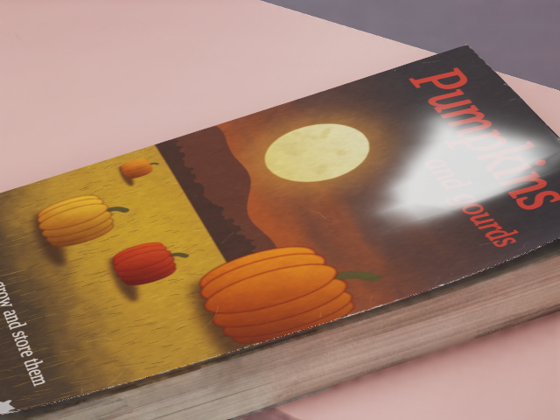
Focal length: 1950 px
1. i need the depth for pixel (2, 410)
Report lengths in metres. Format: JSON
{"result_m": 0.530}
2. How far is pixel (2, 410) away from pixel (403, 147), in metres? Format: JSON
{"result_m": 0.169}
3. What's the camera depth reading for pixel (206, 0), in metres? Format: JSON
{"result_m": 0.749}
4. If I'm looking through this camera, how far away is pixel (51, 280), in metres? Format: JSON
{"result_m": 0.591}
